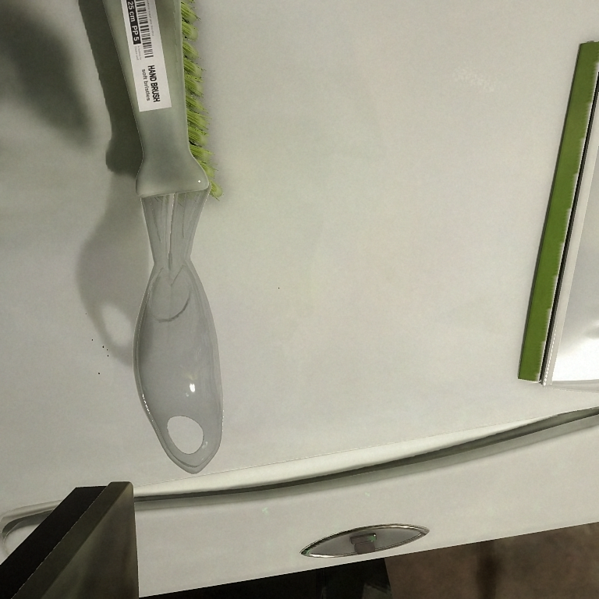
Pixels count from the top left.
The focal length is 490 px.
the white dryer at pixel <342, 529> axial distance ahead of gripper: 0.287 meters
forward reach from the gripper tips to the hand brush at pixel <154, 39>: 0.185 meters
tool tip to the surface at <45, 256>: 0.299 meters
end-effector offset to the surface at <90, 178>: 0.137 meters to the left; 0.085 meters up; 0.241 meters forward
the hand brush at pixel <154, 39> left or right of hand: Left
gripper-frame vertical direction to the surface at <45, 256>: Up
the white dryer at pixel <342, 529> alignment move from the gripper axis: 0.023 meters to the right; 0.167 meters down
